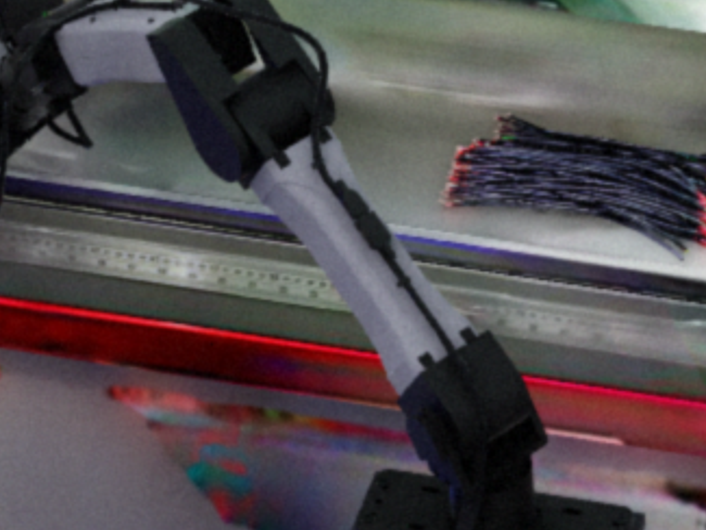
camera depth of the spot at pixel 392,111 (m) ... 4.5
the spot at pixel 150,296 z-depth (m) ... 4.4
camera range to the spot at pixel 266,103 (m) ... 4.0
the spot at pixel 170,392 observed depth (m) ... 4.4
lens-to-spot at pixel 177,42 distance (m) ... 4.0
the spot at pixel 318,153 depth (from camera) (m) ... 4.0
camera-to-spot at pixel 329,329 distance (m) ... 4.3
